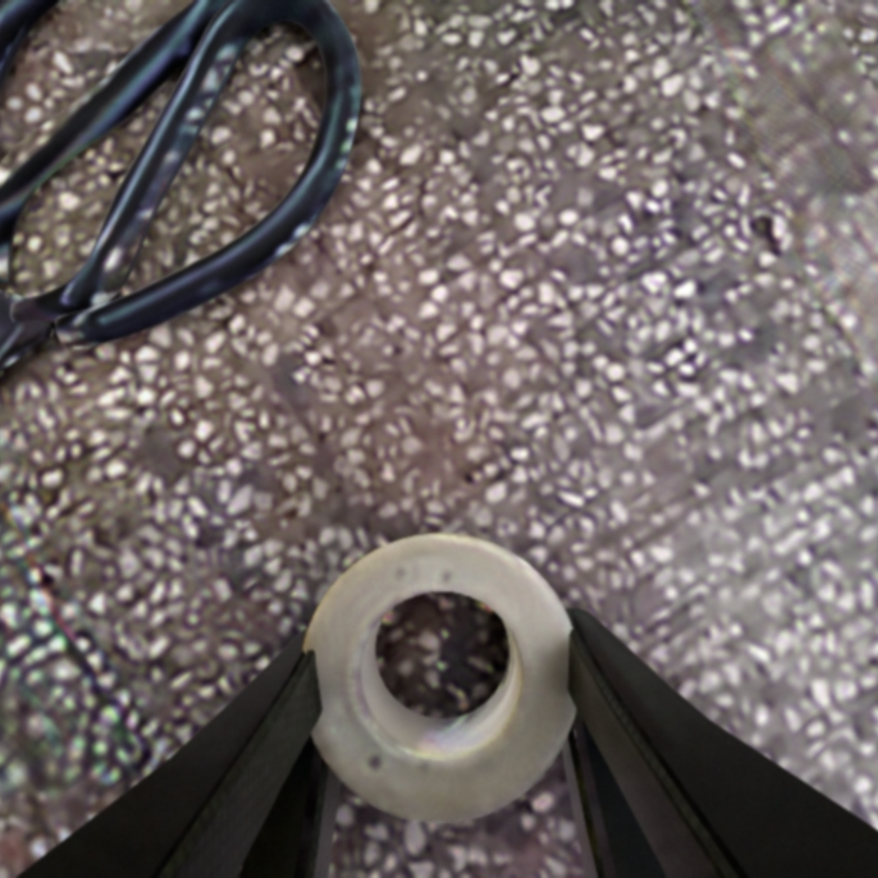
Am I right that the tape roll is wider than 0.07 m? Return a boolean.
false
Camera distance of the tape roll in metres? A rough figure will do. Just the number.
0.08
